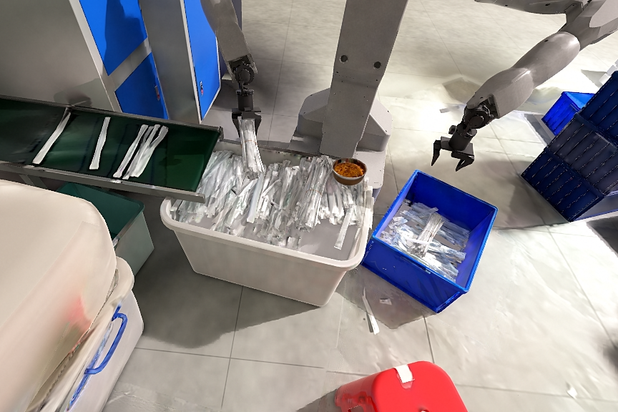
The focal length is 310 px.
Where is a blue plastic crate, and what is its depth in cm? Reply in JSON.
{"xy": [438, 290], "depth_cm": 128.3}
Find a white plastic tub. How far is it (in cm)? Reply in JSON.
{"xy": [272, 272], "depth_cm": 116.9}
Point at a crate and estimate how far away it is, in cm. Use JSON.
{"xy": [609, 109], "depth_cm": 149.5}
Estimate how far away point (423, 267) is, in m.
1.232
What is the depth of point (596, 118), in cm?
154.9
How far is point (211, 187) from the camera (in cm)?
124.3
